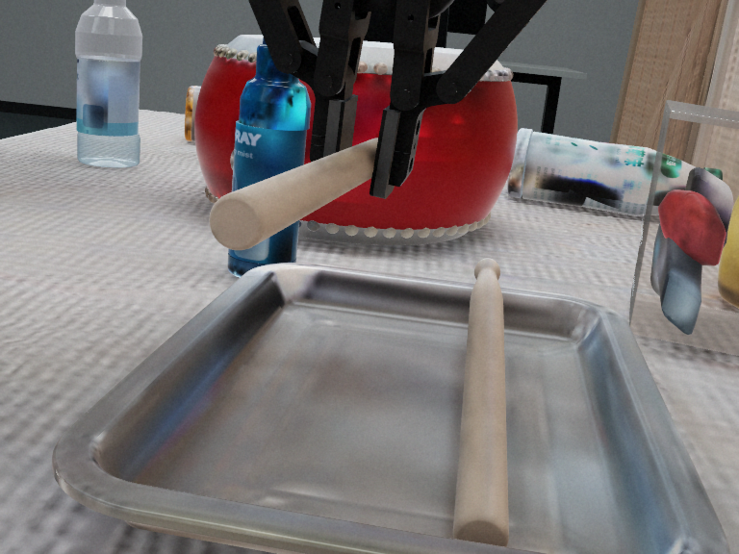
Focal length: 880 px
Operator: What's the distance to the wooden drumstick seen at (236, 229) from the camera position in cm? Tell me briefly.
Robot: The depth is 23.1 cm.
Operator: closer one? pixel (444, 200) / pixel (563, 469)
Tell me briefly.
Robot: Pixel (563, 469) is nearer.
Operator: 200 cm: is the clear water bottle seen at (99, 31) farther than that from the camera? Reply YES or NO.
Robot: NO
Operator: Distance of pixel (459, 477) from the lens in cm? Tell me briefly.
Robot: 26.5 cm.
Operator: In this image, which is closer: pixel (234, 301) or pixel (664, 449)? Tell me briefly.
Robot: Pixel (664, 449) is nearer the lens.
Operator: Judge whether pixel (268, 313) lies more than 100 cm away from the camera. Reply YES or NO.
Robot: NO
